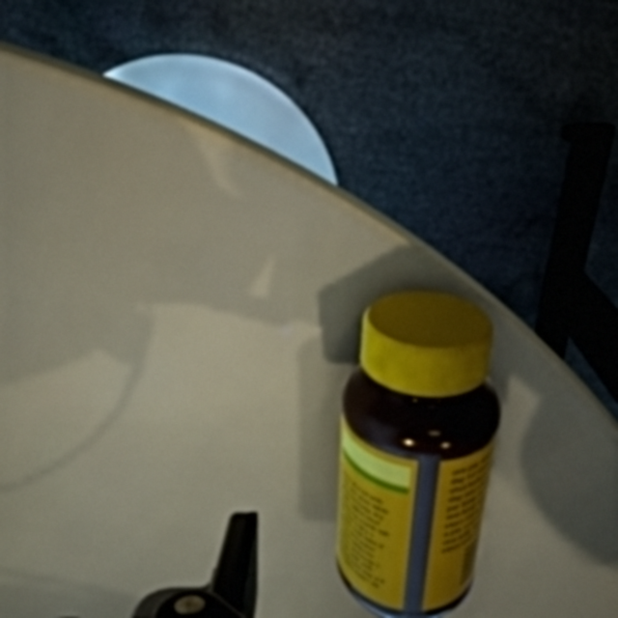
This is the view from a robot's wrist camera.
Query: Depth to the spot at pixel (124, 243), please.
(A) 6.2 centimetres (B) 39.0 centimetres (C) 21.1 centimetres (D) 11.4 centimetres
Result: C
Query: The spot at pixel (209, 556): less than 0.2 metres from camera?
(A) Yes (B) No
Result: B
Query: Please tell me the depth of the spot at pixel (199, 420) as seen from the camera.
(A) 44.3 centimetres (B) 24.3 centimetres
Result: B
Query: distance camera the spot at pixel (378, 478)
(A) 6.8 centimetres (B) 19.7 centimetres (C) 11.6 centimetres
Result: B
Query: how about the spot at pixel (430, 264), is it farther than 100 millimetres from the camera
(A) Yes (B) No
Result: A
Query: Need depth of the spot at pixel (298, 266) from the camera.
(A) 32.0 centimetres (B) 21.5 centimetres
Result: B
